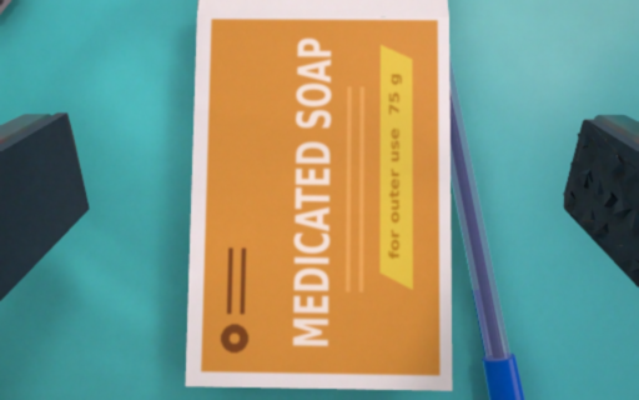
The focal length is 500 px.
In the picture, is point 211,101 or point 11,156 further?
point 211,101

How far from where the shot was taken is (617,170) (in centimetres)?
7.9

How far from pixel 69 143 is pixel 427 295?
79 millimetres

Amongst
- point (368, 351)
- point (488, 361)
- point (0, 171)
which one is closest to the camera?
point (0, 171)

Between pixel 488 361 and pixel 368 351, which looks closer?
pixel 368 351

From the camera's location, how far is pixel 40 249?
0.084 metres

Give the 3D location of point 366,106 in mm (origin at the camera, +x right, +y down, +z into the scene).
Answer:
(11, -21, 112)

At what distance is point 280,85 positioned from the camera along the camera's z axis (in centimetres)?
11.3

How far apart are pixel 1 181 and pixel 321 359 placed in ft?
0.228

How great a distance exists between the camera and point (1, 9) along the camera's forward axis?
0.481 ft

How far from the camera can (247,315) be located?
10.9 cm

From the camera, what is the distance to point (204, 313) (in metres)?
0.109

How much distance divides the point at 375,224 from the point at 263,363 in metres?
0.039

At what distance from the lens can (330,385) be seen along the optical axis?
0.353 ft

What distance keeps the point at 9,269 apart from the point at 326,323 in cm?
6.1

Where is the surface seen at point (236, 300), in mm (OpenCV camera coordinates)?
(-18, 22, 109)

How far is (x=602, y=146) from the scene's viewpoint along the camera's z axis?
8.4 centimetres
